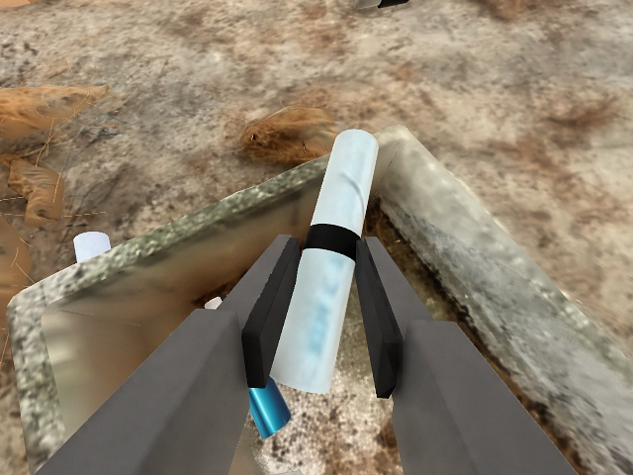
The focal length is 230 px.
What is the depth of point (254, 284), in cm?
4.9
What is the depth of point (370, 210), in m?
0.17
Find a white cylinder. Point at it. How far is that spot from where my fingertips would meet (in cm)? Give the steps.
Where the fingertips would meet: pixel (326, 254), depth: about 8.0 cm
White cylinder: pixel (316, 298), depth: about 6.7 cm
Forward = object depth - fingertip depth = 6.7 - 8.0 = -1.3 cm
Right of the fingertips: about -0.3 cm
Down from the fingertips: about 1.2 cm
Distance = sqrt(forward^2 + right^2 + down^2) = sqrt((-1.3)^2 + (-0.3)^2 + 1.2^2) = 1.8 cm
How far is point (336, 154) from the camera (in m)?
0.09
